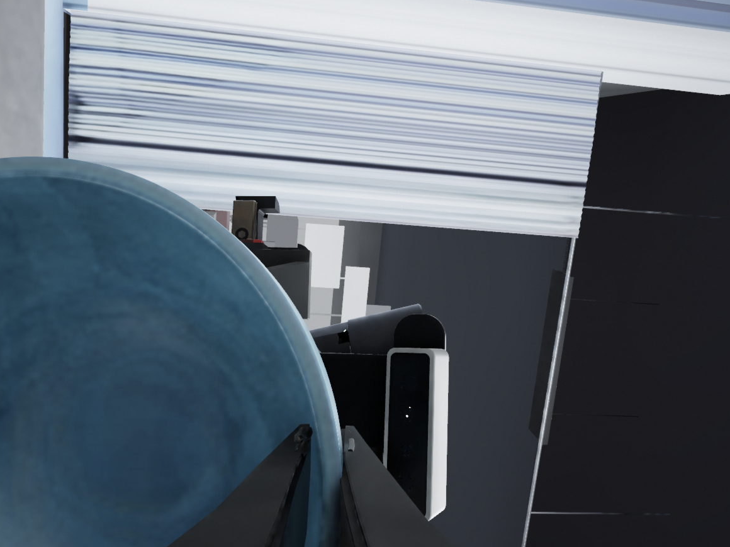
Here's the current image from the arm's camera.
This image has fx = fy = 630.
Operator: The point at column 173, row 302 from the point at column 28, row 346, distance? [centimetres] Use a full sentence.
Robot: The real-world distance between the point at column 173, row 302 and the point at column 28, row 346 is approximately 4.0 cm.
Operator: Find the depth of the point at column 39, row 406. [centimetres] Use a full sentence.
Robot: The point at column 39, row 406 is at a depth of 16.4 cm.
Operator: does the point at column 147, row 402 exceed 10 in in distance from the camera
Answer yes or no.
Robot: No
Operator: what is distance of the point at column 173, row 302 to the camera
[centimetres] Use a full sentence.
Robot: The camera sees the point at column 173, row 302 at a depth of 15.9 cm.
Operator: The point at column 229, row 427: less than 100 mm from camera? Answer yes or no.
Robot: No
